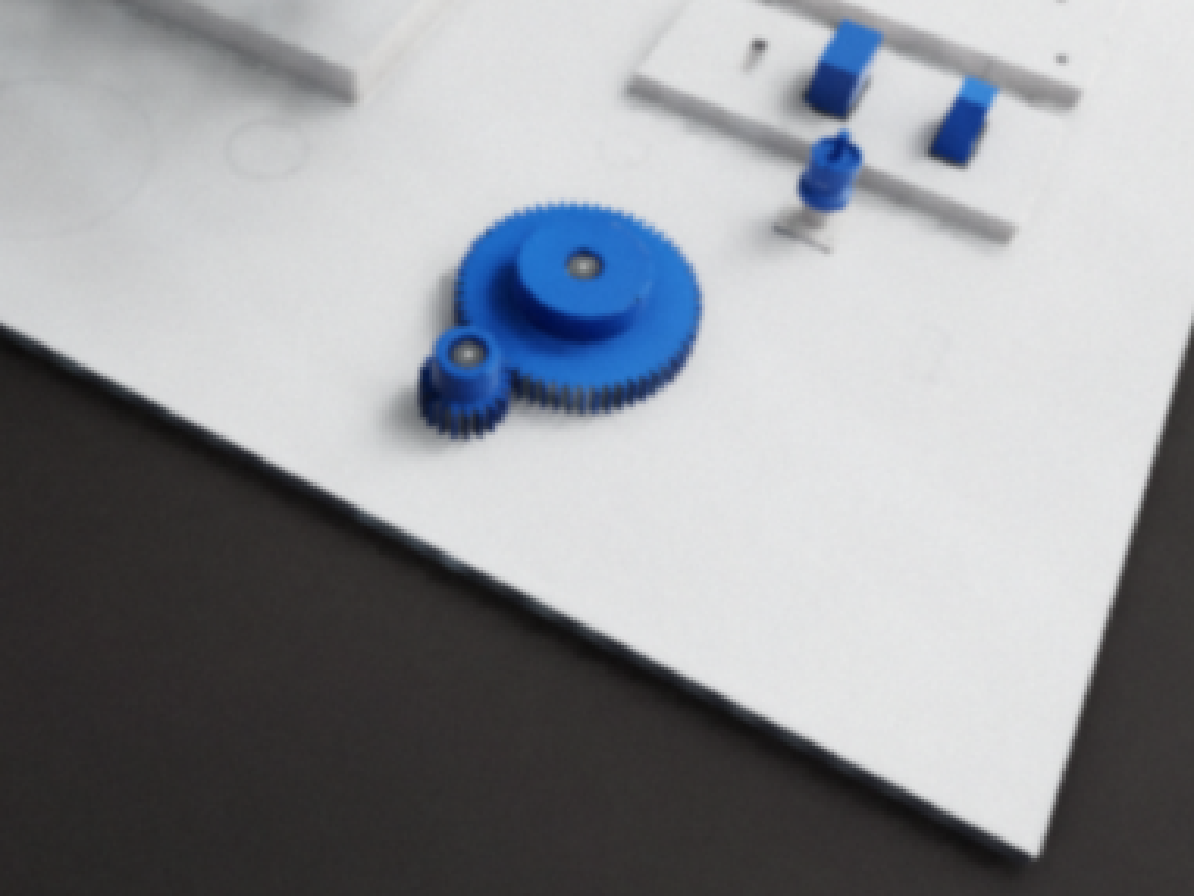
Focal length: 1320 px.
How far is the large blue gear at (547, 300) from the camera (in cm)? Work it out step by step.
Actual size: about 6.1 cm
Edges: (457, 278), (695, 338)
Size in pixels = sqrt((695 - 457)^2 + (338 - 278)^2) = 245 px
Distance from the camera = focal length * actual size / size in pixels = 1320 * 6.1 / 245 = 32.9 cm
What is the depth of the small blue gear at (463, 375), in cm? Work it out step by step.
Actual size: about 2.8 cm
Edges: (463, 325), (463, 441)
Size in pixels = 441 - 325 = 116 px
Distance from the camera = focal length * actual size / size in pixels = 1320 * 2.8 / 116 = 31.9 cm
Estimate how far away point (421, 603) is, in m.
0.297
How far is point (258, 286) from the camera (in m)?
0.340
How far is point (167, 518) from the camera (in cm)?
30.6
